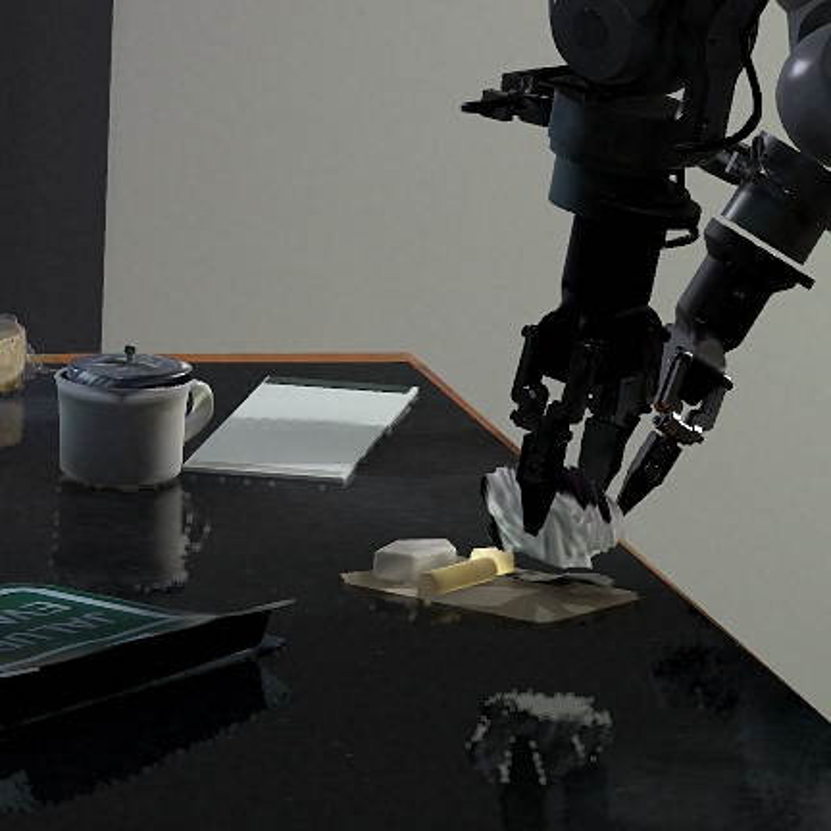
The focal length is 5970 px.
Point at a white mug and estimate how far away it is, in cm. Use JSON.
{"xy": [102, 449], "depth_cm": 353.7}
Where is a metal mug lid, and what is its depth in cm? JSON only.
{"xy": [137, 376], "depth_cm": 353.0}
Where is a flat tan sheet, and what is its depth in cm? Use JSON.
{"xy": [583, 601], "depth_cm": 330.7}
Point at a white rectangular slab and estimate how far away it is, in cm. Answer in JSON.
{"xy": [254, 443], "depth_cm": 367.4}
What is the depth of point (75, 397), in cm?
353.8
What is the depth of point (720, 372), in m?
3.796
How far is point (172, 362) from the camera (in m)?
3.576
